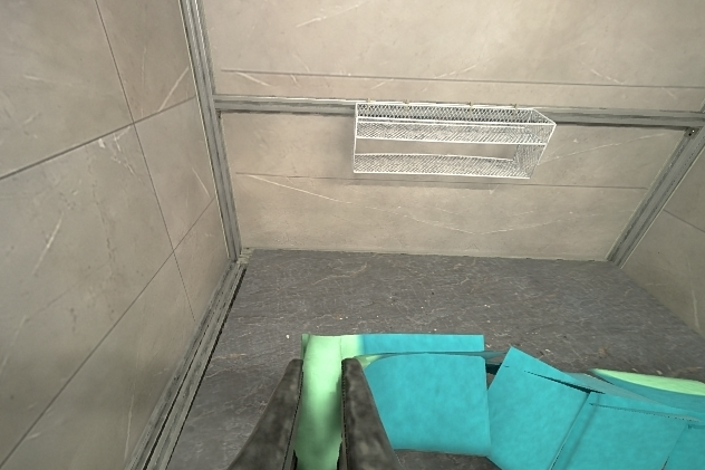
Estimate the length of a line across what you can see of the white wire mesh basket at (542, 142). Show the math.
Actual span ≈ 43.1 cm
Edges: (353, 135), (548, 142)
Span in pixels = √((548 - 353)² + (142 - 135)²) = 195 px
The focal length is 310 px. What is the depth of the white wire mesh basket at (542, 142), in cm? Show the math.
Distance from the camera = focal length × actual span / span in pixels = 310 × 43.1 / 195 = 68.5 cm
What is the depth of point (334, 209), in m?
0.913
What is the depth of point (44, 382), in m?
0.357
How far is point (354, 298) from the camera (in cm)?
78.1
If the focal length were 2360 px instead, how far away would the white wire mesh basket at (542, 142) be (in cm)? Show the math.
Distance from the camera = focal length × actual span / span in pixels = 2360 × 43.1 / 195 = 521.6 cm
